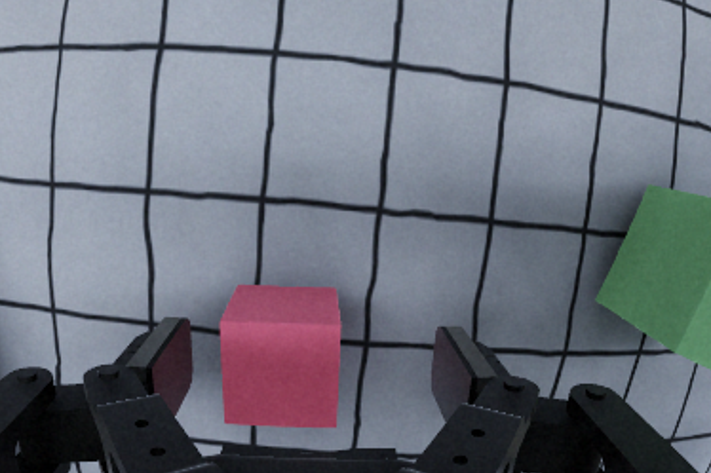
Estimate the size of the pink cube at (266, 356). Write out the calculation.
Real size ≈ 3.4 cm
Edge pixels: (220, 356), (340, 356)
Size in the image = 340 - 220 = 120 px
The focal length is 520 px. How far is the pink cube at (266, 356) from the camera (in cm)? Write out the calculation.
Distance = focal length * real size / size in the image = 520 * 3.4 / 120 = 14.7 cm
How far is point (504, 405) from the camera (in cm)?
9.9
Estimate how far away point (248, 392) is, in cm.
14.2
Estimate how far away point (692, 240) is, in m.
0.139
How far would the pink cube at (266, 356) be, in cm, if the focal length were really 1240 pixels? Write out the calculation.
Distance = focal length * real size / size in the image = 1240 * 3.4 / 120 = 35.1 cm
